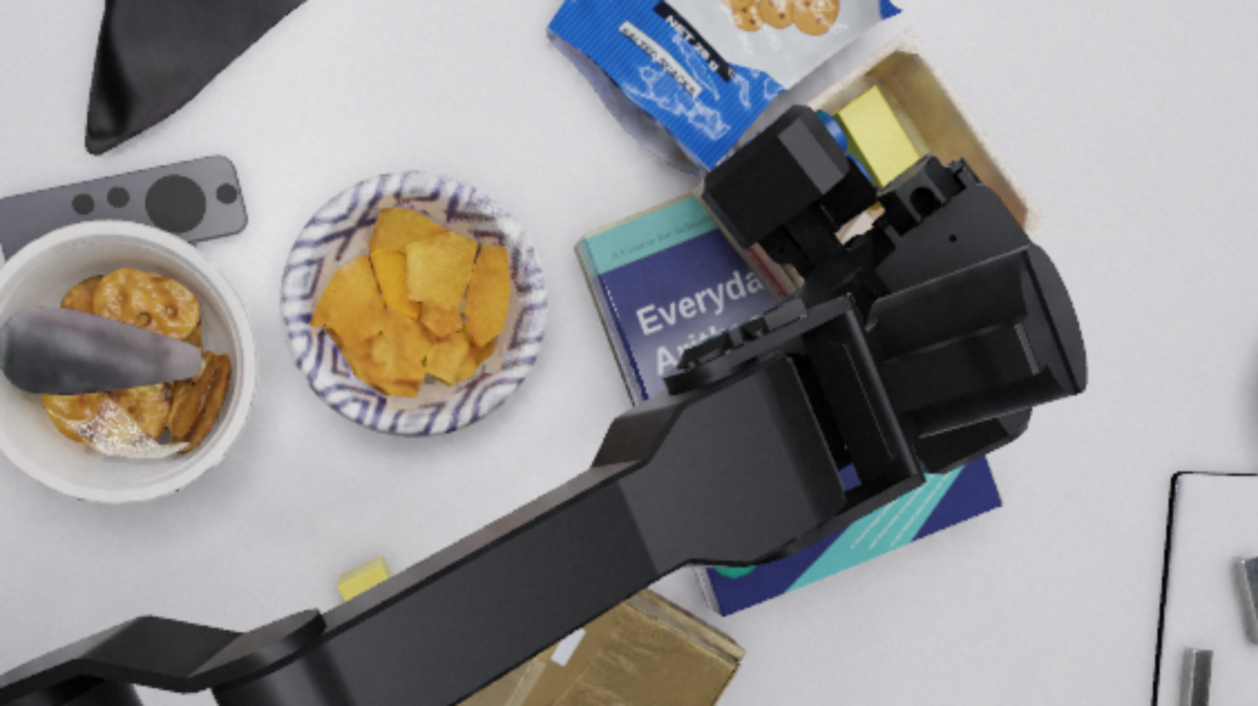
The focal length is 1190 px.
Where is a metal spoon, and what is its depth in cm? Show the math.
Location: (124, 349)
Edges: (17, 388), (24, 308)
Span in pixels = sqrt((24 - 17)^2 + (388 - 308)^2) = 80 px
True span ≈ 4.4 cm
Depth = focal length * true span / span in pixels = 1190 * 4.4 / 80 = 65.5 cm
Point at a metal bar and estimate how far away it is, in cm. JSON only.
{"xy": [1194, 700], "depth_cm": 77.1}
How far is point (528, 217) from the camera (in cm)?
72.1
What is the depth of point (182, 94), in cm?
68.8
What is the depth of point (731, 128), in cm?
68.9
